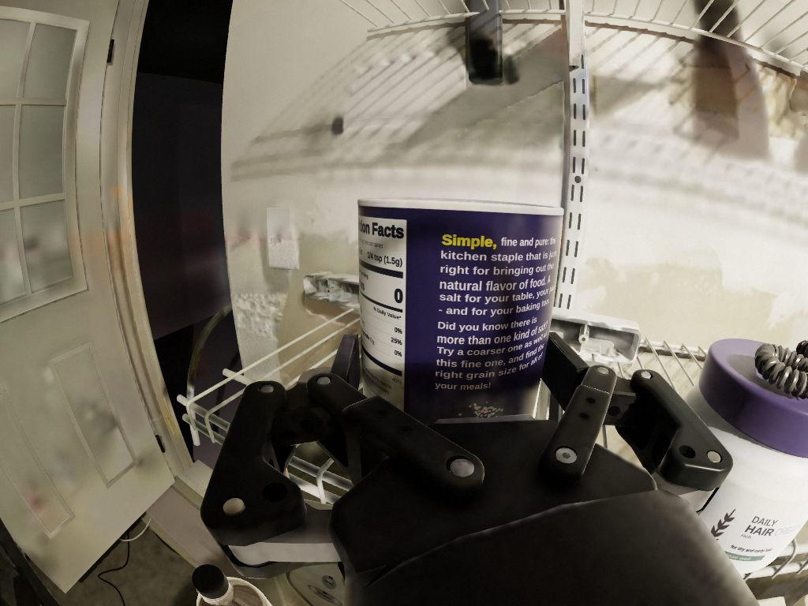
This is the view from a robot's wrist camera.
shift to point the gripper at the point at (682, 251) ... Right: 31 centimeters and up: 3 centimeters.
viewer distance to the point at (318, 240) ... 52 centimeters.
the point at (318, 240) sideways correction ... Left: 14 centimeters.
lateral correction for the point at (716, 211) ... Right.
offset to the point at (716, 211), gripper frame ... Right: 35 centimeters, up: 8 centimeters and forward: 14 centimeters.
